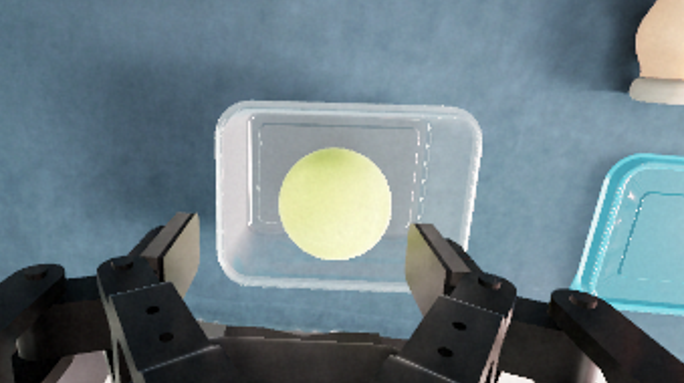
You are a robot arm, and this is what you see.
Question: Grasp planning: width of the bright yellow ball?
[A] 0.061 m [B] 0.032 m
Answer: [A]

Question: What distance separates the bright yellow ball from the camera?
[A] 0.398 m [B] 1.346 m [C] 0.217 m [D] 0.732 m
Answer: [C]

